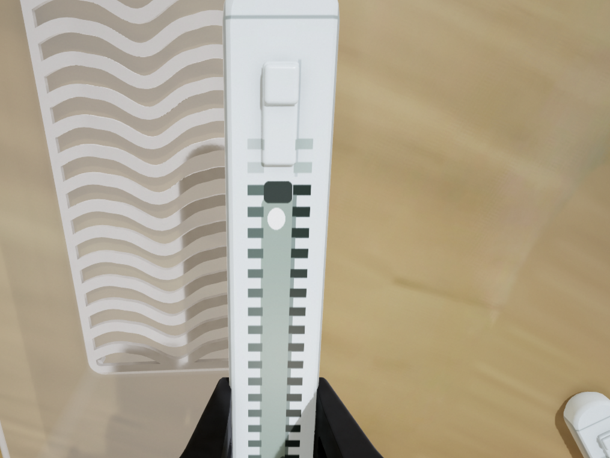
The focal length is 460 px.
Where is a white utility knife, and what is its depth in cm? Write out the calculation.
Location: (267, 334)
Edges: (226, 259), (325, 259)
Size in pixels = 325 - 226 = 99 px
Actual size ≈ 2.2 cm
Distance from the camera = focal length × actual size / size in pixels = 460 × 2.2 / 99 = 10.2 cm
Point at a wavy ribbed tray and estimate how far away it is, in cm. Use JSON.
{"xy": [46, 30], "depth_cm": 16.8}
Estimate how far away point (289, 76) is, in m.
0.088
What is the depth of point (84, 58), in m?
0.171
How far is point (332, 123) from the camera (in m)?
0.096
